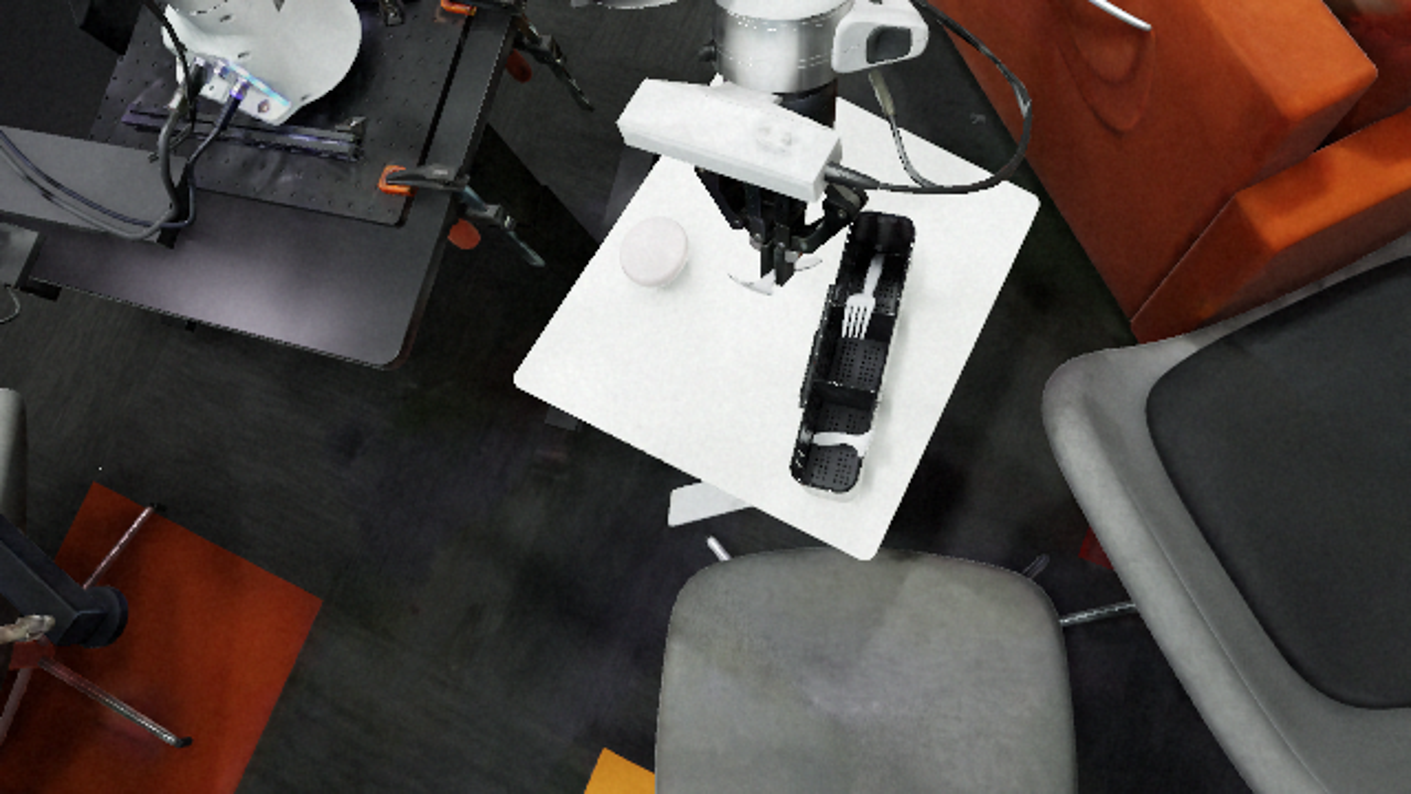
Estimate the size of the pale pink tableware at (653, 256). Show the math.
True size ≈ 7.8 cm
Opposite edges: (653, 216), (653, 288)
Size in the image = 288 - 216 = 72 px
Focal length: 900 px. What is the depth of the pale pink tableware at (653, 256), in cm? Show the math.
Depth = focal length × true size / size in the image = 900 × 7.8 / 72 = 97.5 cm
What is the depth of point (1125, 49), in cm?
99.3
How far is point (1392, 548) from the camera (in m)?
1.016
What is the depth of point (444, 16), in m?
1.005
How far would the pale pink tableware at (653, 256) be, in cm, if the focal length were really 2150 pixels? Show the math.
Depth = focal length × true size / size in the image = 2150 × 7.8 / 72 = 232.9 cm
